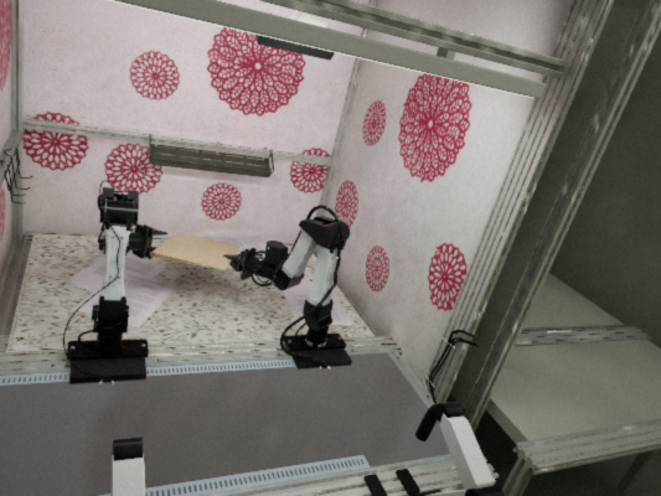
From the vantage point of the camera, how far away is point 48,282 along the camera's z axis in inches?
64.15

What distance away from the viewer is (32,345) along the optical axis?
135.5cm

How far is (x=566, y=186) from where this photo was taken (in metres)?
1.349

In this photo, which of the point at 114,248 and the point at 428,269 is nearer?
the point at 114,248

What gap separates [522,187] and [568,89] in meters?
0.245

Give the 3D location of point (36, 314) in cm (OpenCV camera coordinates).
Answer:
(-85.3, 19.3, 147.3)

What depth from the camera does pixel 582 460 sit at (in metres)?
1.473

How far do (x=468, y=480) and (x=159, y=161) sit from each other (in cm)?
150.7

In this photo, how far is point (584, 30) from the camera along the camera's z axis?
1132 millimetres

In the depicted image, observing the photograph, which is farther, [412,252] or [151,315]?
[412,252]

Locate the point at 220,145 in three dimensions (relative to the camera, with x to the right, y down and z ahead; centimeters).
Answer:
(-43.6, -40.4, 201.0)

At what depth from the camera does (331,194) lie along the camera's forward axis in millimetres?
2293

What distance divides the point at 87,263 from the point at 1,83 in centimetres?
62.2

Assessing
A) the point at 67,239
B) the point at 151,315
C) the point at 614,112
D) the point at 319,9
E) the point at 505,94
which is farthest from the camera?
the point at 67,239

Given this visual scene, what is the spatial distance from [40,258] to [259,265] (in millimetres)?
766

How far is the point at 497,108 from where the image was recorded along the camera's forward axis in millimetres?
1393

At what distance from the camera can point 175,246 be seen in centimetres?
170.4
